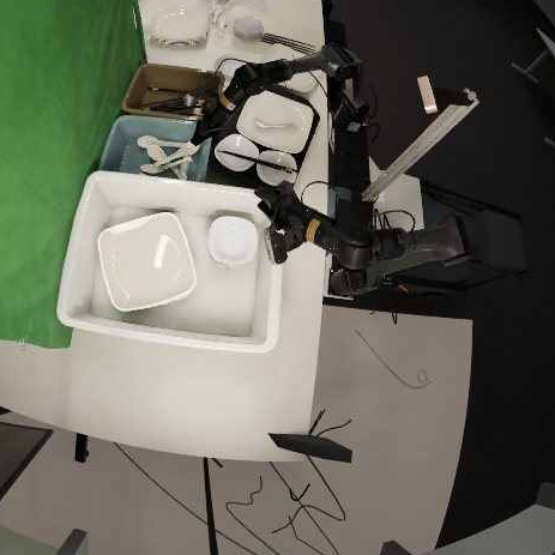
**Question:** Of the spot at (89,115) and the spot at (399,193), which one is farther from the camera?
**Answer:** spot at (399,193)

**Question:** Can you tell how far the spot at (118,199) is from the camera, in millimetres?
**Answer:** 817

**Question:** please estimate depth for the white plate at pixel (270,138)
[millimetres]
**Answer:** 996

